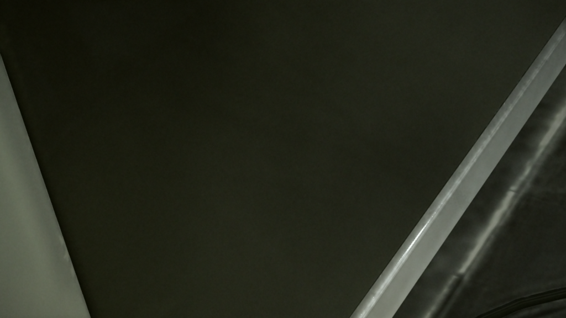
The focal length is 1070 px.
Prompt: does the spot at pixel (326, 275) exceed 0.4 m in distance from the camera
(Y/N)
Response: N

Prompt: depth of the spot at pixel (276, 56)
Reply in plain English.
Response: The spot at pixel (276, 56) lies at roughly 0.266 m from the camera.

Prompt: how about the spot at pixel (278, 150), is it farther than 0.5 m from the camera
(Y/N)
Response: N

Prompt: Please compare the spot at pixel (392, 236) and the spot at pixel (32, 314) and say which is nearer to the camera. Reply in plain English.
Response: Between the spot at pixel (392, 236) and the spot at pixel (32, 314), the one closer to the camera is the spot at pixel (32, 314).

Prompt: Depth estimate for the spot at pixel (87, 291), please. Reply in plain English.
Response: Looking through the camera, the spot at pixel (87, 291) is about 0.228 m away.

